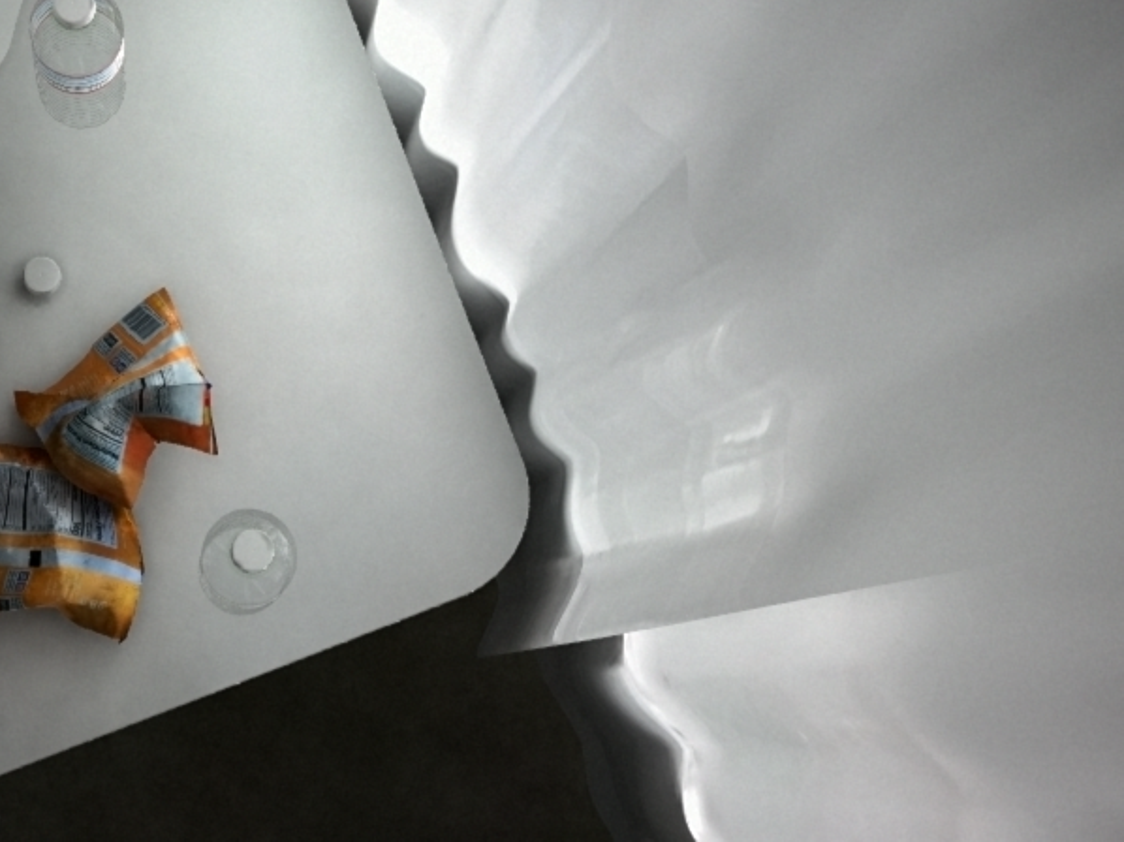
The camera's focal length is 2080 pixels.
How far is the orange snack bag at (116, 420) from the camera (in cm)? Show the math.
Real size ≈ 12.3 cm
Opposite edges: (54, 465), (199, 363)
Apparent size = √((199 − 54)² + (465 − 363)²) = 177 px
Distance from the camera = focal length × real size / apparent size = 2080 × 12.3 / 177 = 144.5 cm
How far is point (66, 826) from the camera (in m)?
2.170
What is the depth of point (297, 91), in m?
1.550
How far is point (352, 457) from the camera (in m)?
1.513
